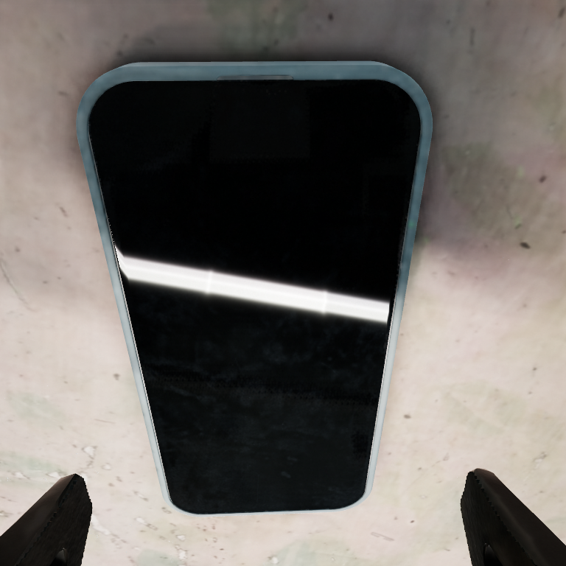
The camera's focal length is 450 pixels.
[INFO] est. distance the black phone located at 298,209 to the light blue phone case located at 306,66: 30 millimetres
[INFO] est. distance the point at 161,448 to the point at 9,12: 121 millimetres
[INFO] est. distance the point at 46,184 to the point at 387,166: 82 millimetres
